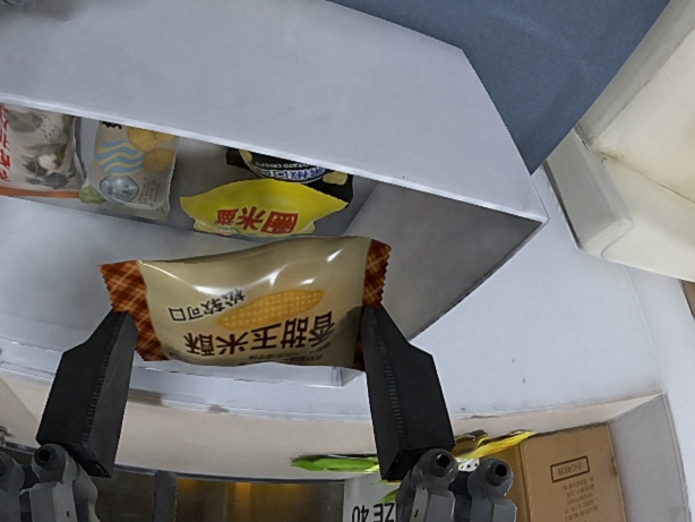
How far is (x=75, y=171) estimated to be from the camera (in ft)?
0.821

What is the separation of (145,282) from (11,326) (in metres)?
0.206

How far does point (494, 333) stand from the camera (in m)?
0.538

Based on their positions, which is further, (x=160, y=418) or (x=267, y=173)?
(x=160, y=418)

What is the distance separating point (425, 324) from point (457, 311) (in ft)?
0.992

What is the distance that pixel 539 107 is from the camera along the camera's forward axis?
27.9 centimetres

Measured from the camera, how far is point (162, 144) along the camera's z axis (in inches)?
8.99

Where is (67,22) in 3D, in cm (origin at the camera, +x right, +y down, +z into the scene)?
(-9.3, -8.1, 11.8)

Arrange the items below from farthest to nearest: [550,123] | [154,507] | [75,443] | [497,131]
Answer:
[154,507] > [550,123] > [497,131] > [75,443]

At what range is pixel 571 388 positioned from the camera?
54.7cm

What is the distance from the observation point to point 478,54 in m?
0.241

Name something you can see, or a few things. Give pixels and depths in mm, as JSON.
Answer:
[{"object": "green snack pack", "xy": [316, 462], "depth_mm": 568}, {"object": "bright yellow snack bag", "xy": [288, 199], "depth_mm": 264}]

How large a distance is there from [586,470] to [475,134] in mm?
721

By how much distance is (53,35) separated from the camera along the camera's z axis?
0.112 metres

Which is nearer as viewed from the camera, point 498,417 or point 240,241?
point 240,241

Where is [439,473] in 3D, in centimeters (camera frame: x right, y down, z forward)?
(2.1, 4.5, 8.8)

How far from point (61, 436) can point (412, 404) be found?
0.081 metres

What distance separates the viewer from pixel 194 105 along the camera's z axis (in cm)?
12.1
